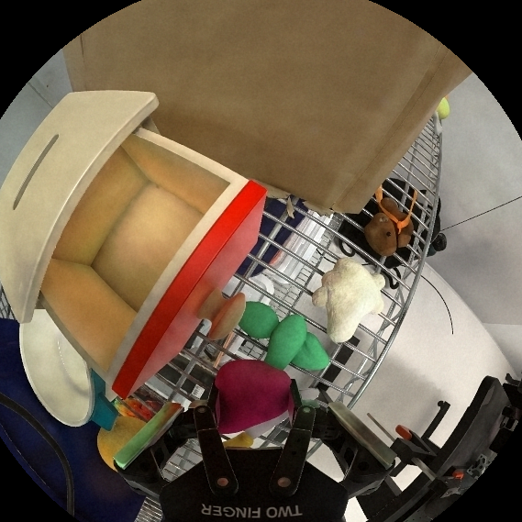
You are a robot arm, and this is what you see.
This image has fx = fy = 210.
Distance from the end of the fingers to the open box at <108, 224>, please. [mm] -> From the end effector fingertips to the open box at <108, 224> it is 191 mm.
Distance from the end of the fingers to the brown plush animal, please. [mm] -> From the end effector fingertips to the brown plush animal it is 168 mm.
